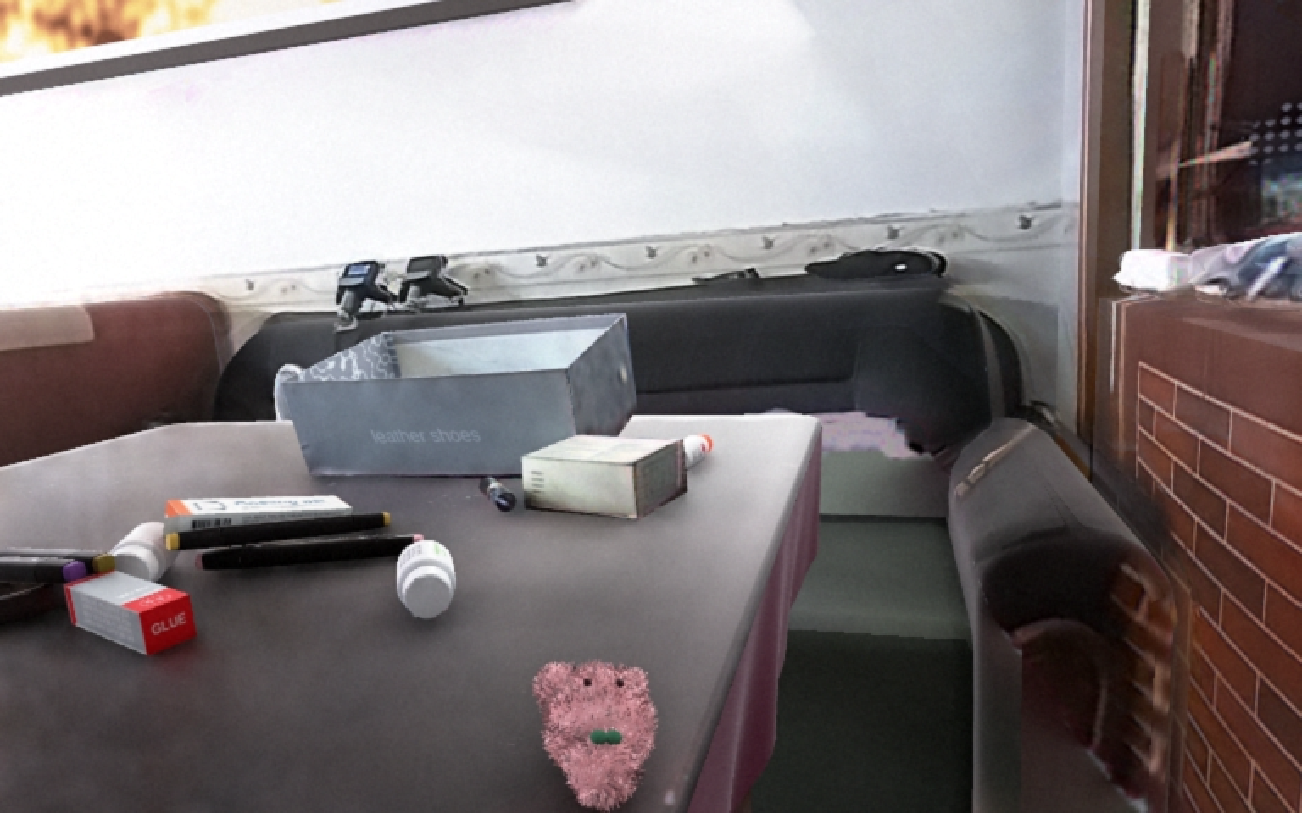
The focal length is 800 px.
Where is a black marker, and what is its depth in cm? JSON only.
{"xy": [377, 544], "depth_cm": 55.7}
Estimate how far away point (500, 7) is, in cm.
203.0
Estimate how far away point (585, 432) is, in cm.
73.2
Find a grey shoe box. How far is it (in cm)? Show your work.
Pixel: (414, 409)
Edges: (291, 417), (635, 390)
Size in the image = sqrt((635 - 291)**2 + (417 - 390)**2) = 345 px
Physical size ~ 34.1 cm
Distance = focal length * physical size / size in the image = 800 * 34.1 / 345 = 79.1 cm
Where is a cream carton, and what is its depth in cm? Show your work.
Pixel: (567, 486)
Edges: (522, 474), (686, 480)
Size in the image = sqrt((686 - 522)**2 + (480 - 474)**2) = 164 px
Physical size ~ 13.3 cm
Distance = focal length * physical size / size in the image = 800 * 13.3 / 164 = 64.9 cm
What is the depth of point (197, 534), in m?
0.535
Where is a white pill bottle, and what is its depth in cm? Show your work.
Pixel: (424, 568)
Edges: (396, 579), (456, 579)
Size in the image = 456 - 396 = 60 px
Physical size ~ 3.3 cm
Distance = focal length * physical size / size in the image = 800 * 3.3 / 60 = 44.0 cm
